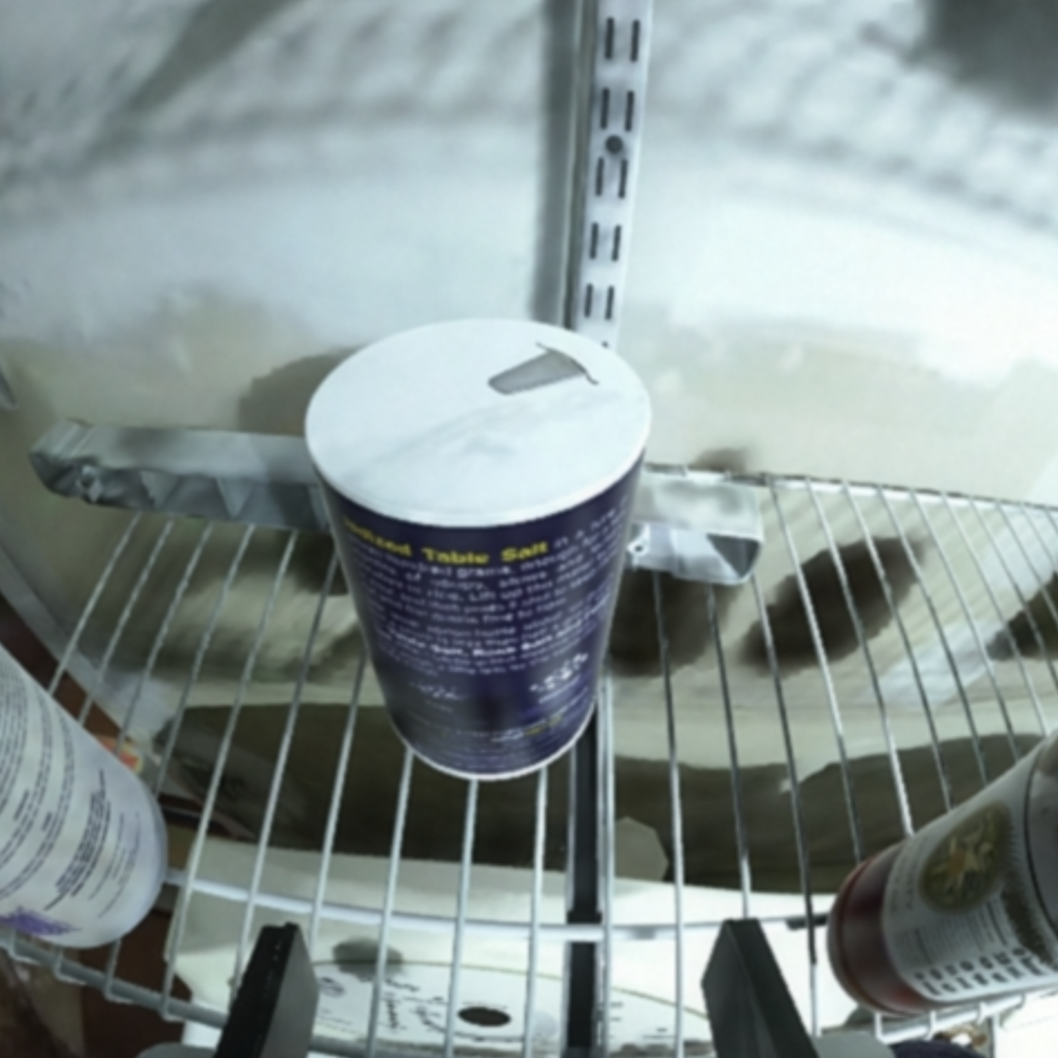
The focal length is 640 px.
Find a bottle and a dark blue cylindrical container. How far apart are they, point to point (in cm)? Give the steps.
Bottle: at (1007, 898), depth ≈ 9.6 cm
Dark blue cylindrical container: at (543, 422), depth ≈ 14.6 cm
Gap in the image plane ≈ 15.0 cm
Depth gap = 14.6 - 9.6 = 5.0 cm
Total distance = √(gap in the image plane² + depth gap²) = √(15.0² + 5.0²) = 15.8 cm
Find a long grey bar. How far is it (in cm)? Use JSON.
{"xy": [231, 487], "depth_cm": 30.9}
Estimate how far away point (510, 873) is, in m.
0.343
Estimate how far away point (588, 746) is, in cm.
25.2
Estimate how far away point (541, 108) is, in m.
0.233
